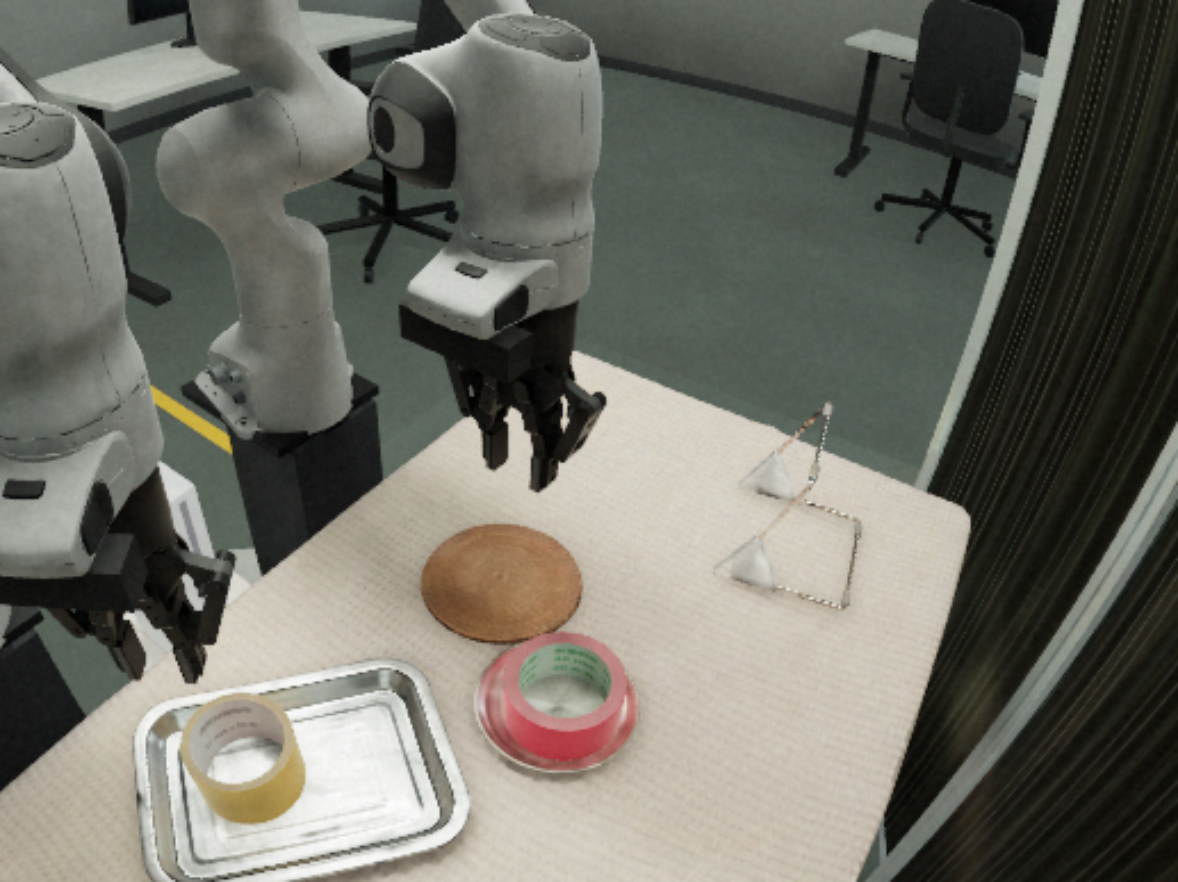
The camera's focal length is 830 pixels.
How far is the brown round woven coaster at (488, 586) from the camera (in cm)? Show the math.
True size ≈ 15.5 cm
Edge pixels: (422, 584), (582, 584)
Apparent size = 582 - 422 = 160 px
Distance = focal length × true size / apparent size = 830 × 15.5 / 160 = 80.4 cm
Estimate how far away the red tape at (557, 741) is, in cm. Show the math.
True size ≈ 9.8 cm
Edge pixels: (504, 696), (626, 696)
Apparent size = 626 - 504 = 122 px
Distance = focal length × true size / apparent size = 830 × 9.8 / 122 = 66.7 cm
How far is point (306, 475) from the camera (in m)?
0.963
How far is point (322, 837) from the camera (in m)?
0.562
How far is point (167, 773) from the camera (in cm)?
58.7
